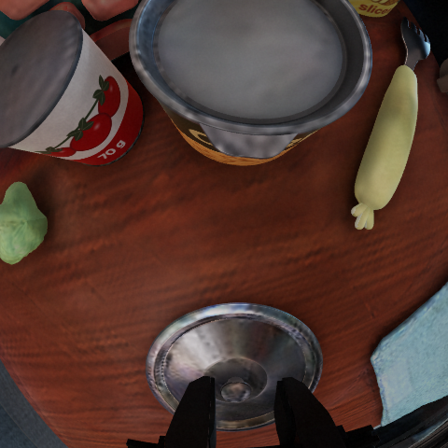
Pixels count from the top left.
**How close are the fingertips to the point at [79, 177], distance-wise?
A: 138 millimetres
B: 81 millimetres**
A

**Which of the point at [441, 222] or the point at [203, 309] is nearest the gripper's fingertips?
A: the point at [441, 222]
B: the point at [203, 309]**
B

